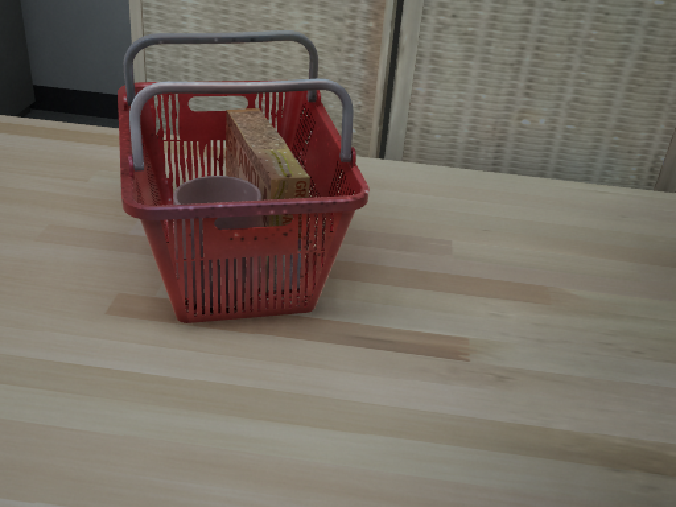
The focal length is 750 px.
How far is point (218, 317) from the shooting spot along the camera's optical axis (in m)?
0.673

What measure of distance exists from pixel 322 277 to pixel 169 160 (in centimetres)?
25.8

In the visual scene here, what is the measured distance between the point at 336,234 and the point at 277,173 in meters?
0.077

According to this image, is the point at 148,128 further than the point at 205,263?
Yes

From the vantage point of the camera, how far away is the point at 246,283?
0.650 m

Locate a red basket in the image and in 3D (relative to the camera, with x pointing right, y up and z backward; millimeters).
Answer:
[137,200], at (-161, 43, -606)

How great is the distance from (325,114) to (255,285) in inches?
7.93

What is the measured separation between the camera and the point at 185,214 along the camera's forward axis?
22.61 inches

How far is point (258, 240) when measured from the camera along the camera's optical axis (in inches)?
24.35

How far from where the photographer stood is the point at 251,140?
71.1 cm

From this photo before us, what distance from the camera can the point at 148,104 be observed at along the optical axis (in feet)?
2.601

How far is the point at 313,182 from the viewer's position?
2.457ft

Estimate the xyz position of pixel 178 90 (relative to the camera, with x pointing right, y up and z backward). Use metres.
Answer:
(-0.124, 0.128, -0.588)

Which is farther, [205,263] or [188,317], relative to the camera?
[188,317]

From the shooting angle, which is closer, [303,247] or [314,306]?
[303,247]

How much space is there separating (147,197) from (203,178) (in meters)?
0.054

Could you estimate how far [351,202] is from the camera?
60.2cm

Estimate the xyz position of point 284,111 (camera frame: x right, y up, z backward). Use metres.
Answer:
(-0.059, 0.157, -0.832)
